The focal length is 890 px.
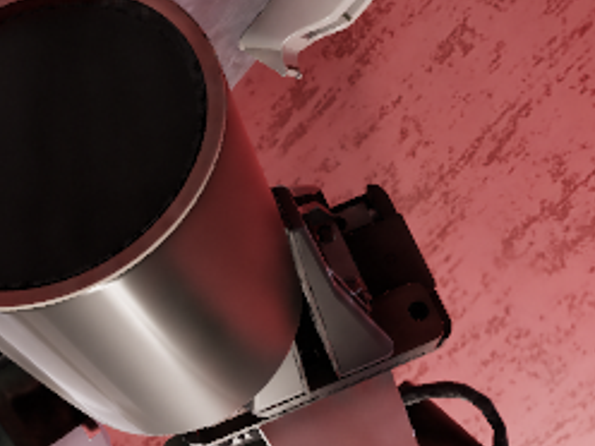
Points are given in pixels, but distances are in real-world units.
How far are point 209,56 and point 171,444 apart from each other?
0.291 meters

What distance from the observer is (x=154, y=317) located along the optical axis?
0.181 meters

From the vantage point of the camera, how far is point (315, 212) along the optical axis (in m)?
0.294

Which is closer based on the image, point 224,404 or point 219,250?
point 219,250

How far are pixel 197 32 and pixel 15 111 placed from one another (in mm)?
42

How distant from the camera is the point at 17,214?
17.4 centimetres

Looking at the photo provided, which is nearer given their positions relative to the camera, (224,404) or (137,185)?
(137,185)

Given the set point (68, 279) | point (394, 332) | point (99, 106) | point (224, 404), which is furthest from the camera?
point (394, 332)

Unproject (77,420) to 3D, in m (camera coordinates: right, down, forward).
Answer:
(-0.143, 0.129, 0.568)

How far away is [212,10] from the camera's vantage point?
0.640m

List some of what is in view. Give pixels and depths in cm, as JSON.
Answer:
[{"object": "desk accessory", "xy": [325, 3], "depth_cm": 68.3}, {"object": "cup", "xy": [157, 245], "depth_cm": 16.3}]

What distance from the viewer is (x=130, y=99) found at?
7.17 inches

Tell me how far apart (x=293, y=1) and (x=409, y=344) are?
45.1cm

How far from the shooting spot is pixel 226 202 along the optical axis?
0.179 meters

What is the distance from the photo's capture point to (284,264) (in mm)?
229

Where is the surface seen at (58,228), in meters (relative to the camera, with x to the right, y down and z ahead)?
(-0.046, 0.001, 0.171)

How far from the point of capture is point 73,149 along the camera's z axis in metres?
0.179

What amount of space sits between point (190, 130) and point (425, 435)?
227 mm
